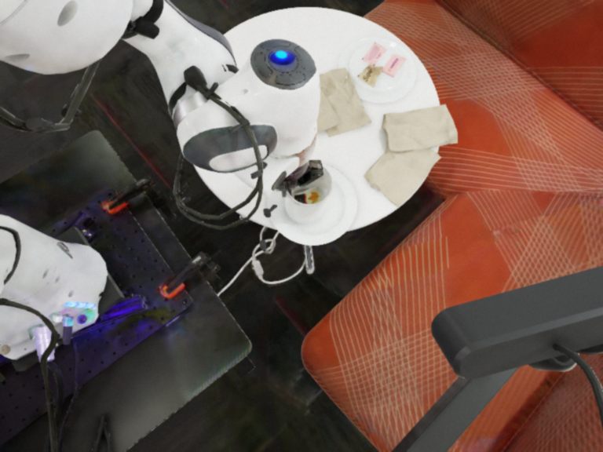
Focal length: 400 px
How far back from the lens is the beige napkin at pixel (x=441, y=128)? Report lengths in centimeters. 92.2
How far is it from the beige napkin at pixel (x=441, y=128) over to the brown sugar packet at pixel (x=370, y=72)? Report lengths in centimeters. 21.2
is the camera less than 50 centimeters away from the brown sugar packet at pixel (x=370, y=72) no
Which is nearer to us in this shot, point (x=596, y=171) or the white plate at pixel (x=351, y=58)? white plate at pixel (x=351, y=58)
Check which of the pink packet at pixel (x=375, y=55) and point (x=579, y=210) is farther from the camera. point (x=579, y=210)
